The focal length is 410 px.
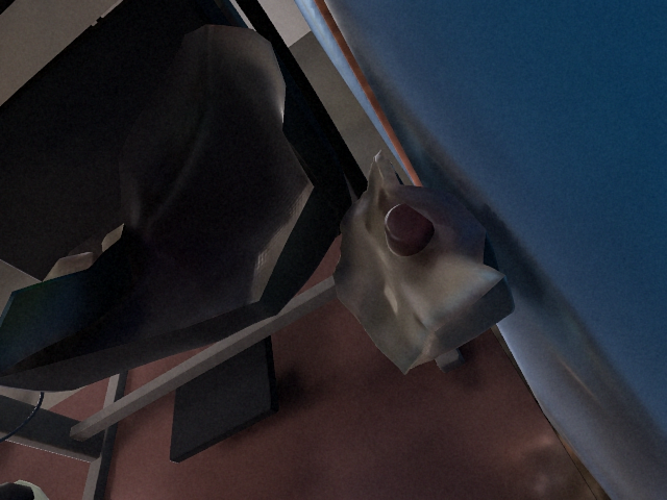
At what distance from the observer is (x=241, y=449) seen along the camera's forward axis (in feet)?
2.887

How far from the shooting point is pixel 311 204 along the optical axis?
8.97 inches

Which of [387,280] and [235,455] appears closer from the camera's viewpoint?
[387,280]

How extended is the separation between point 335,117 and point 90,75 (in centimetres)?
136.2

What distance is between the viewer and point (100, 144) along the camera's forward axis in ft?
1.021

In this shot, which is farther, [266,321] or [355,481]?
[266,321]

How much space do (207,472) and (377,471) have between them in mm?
411

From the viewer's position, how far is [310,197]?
0.742 ft

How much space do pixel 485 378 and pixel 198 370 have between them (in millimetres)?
623

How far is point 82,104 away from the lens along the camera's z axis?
0.291 metres

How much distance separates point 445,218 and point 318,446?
73.7 cm

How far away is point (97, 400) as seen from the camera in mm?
1266

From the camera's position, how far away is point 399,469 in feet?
2.263

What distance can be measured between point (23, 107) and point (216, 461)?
2.739 ft

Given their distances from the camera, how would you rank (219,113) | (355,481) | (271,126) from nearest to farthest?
1. (271,126)
2. (219,113)
3. (355,481)

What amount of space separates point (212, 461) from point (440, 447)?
0.521 meters

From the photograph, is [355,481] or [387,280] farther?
[355,481]

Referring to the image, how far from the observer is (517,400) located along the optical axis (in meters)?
0.659

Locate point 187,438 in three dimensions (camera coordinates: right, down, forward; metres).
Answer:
(-0.310, 0.399, 0.859)

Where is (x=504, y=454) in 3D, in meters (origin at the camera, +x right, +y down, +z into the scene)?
(0.264, 0.315, 0.624)

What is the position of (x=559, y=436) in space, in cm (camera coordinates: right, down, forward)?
(33.7, 27.9, 60.5)

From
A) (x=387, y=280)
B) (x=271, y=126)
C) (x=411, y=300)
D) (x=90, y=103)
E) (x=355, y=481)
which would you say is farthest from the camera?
(x=355, y=481)

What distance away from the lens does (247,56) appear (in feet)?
0.762
